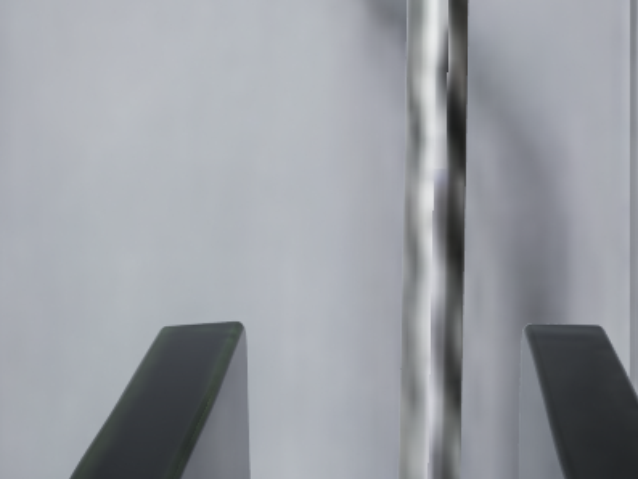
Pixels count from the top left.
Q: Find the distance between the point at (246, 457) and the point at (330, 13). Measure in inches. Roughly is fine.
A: roughly 4 inches
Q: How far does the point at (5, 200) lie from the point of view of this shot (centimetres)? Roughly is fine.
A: roughly 16 centimetres
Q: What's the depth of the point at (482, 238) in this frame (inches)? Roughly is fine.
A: roughly 8 inches
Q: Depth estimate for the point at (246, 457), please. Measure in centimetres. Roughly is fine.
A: roughly 11 centimetres
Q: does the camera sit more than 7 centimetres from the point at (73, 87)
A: yep
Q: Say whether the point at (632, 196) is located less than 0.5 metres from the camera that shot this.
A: yep
